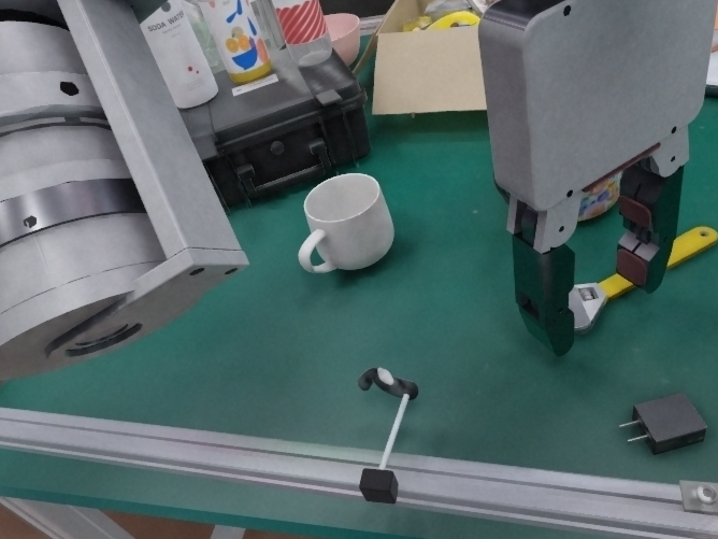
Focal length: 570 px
The camera sees the black phone charger @ (655, 417) at a depth of 42 centimetres.
The direct distance between the black phone charger @ (655, 417) and the white mug @ (342, 210) works out to 40 centimetres.
In this image, the depth of the white mug @ (342, 210) is roughly 69 centimetres.
Along the camera's viewing axis, pixel (708, 392) is 45 centimetres out.
The straight-line distance between pixel (708, 392) and pixel (343, 412) is 31 centimetres.
The estimated depth of pixel (408, 157) from the camera is 80 centimetres.
